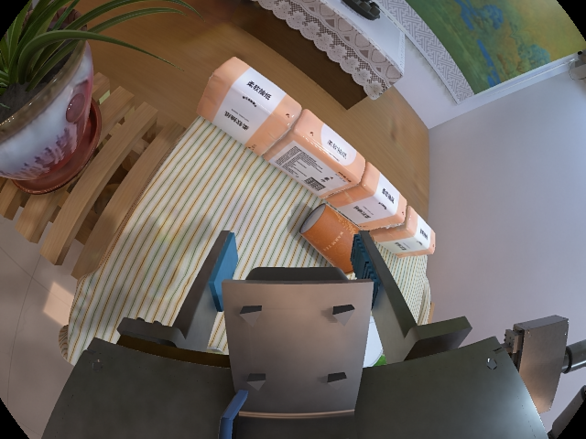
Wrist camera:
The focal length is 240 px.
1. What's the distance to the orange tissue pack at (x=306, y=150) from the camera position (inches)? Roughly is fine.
11 in or so.
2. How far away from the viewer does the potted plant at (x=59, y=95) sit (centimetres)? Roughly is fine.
Looks like 10 cm.
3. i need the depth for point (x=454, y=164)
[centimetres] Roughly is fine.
Around 120 cm.
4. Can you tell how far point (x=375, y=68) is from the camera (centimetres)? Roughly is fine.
Somewhere near 73 cm.
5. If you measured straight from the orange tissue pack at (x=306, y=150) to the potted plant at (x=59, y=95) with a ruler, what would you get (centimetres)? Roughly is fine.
They're about 27 cm apart.
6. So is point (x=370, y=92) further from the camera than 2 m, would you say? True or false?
false
